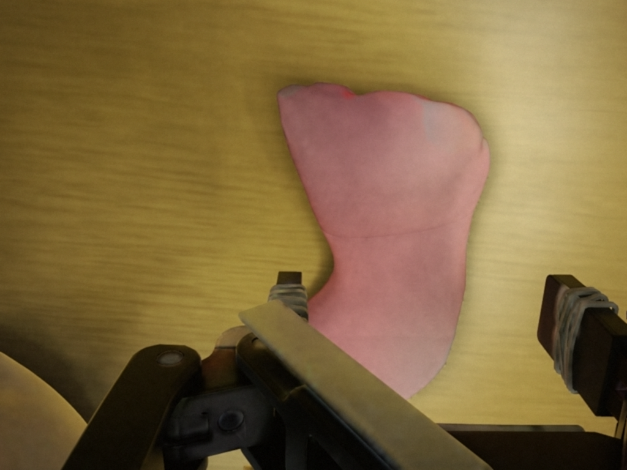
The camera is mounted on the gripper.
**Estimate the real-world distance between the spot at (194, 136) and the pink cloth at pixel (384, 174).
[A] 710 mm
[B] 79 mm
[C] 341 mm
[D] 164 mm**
B

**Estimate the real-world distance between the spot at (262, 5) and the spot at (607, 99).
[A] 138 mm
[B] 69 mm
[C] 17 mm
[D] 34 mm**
A

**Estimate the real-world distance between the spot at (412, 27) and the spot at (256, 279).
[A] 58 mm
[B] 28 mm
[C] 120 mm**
C

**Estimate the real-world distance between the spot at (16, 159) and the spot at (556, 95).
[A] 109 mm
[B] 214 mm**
B

